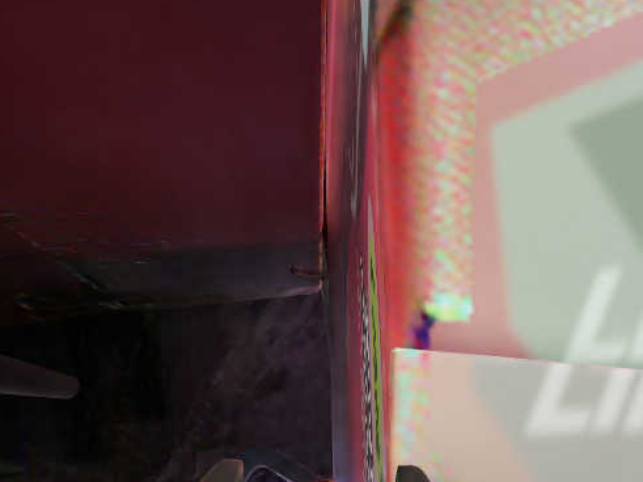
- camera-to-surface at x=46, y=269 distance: 69.4 centimetres
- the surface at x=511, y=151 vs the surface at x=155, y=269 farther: the surface at x=155, y=269
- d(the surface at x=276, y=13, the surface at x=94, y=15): 6.8 centimetres
